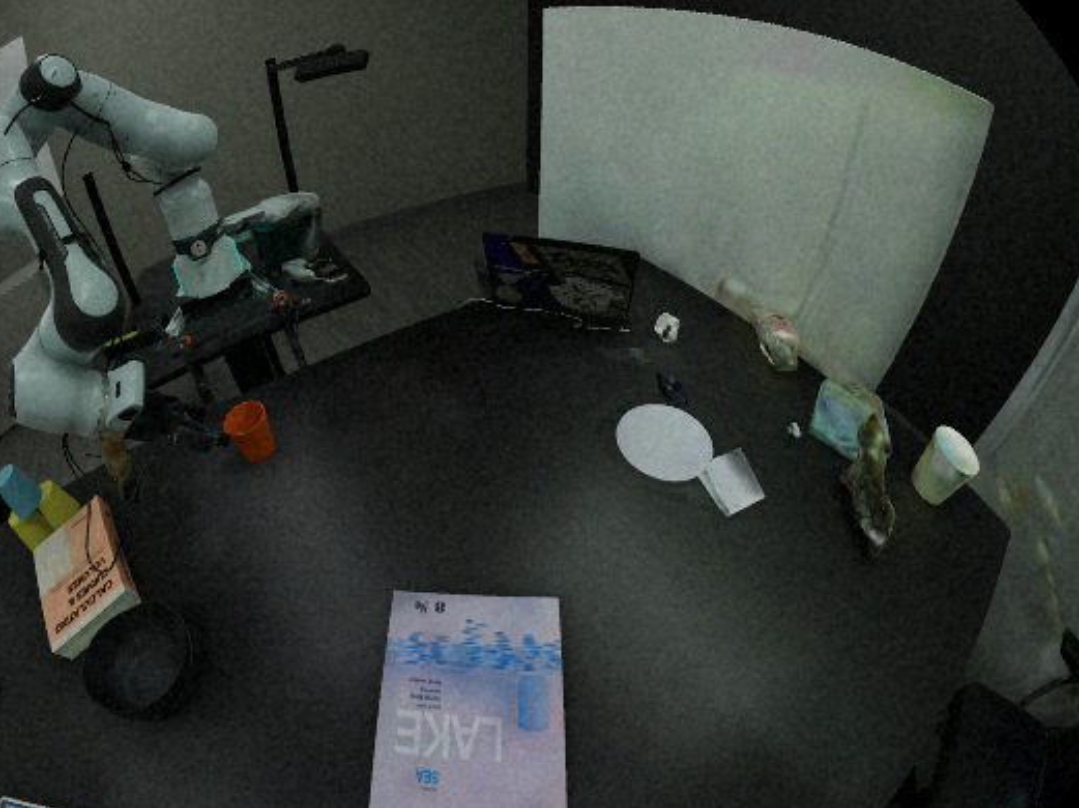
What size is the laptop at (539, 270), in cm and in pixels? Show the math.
Real size: about 30.5 cm
Opposite edges: (486, 263), (633, 285)
Size in pixels = sqrt((633 - 486)^2 + (285 - 263)^2) = 149 px
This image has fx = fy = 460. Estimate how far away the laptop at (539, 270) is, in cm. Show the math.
Depth = focal length * real size / size in pixels = 460 * 30.5 / 149 = 94.2 cm
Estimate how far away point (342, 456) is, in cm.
73.1
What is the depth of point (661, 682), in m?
0.482
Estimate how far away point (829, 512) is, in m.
0.632
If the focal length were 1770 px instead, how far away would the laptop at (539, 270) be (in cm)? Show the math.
Depth = focal length * real size / size in pixels = 1770 * 30.5 / 149 = 362.3 cm
